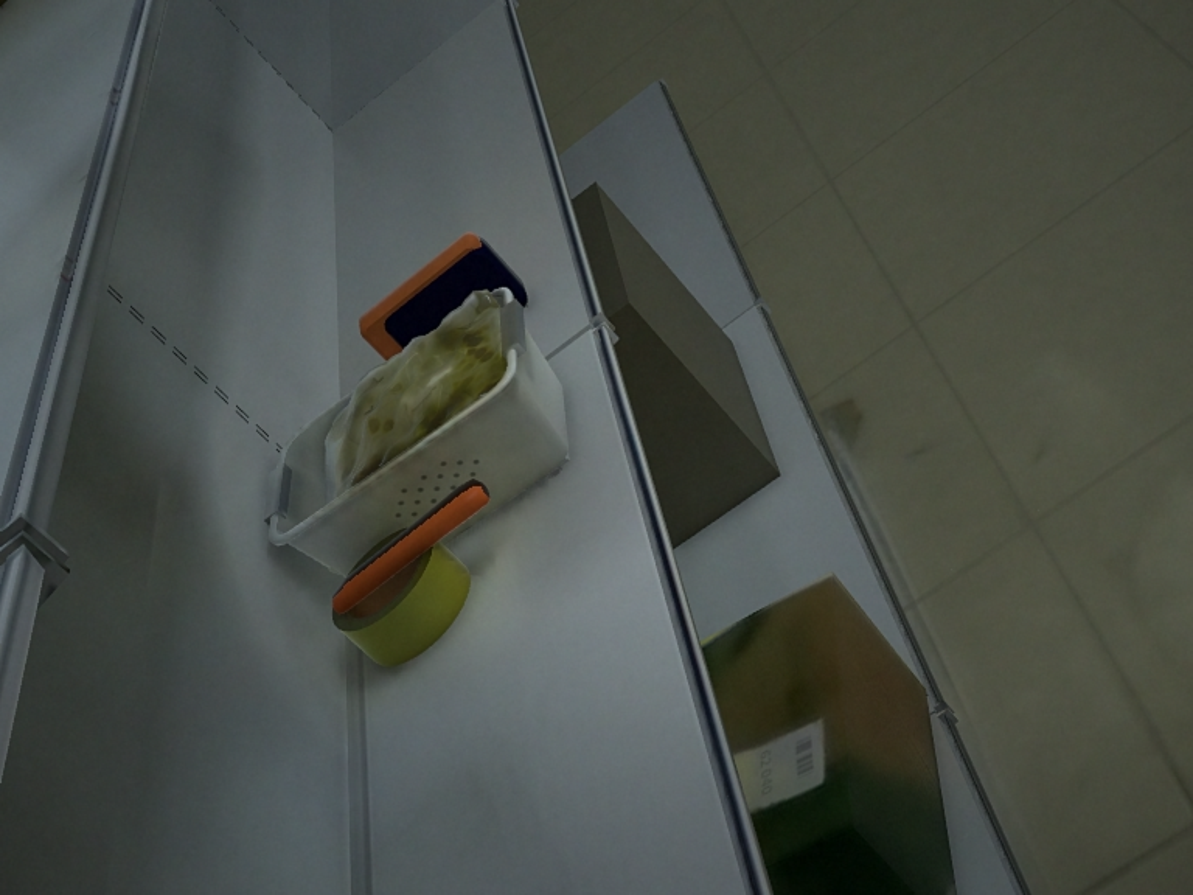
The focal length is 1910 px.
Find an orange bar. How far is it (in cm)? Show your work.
Position in the image: (370, 580)
Edge pixels: (332, 607), (484, 486)
Span in the image = √((484 − 332)² + (607 − 486)²) = 194 px
Real span ≈ 15.0 cm
Distance = focal length × real span / span in the image = 1910 × 15.0 / 194 = 147.7 cm
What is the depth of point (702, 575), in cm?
230.4
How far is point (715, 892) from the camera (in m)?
1.060
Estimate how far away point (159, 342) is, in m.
1.574
